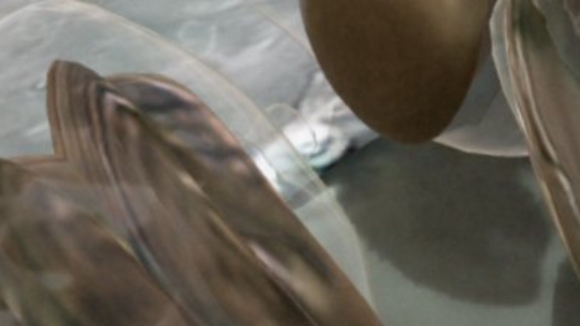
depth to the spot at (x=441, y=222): 0.307m.
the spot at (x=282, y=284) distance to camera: 0.200m.
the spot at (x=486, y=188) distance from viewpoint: 0.311m.
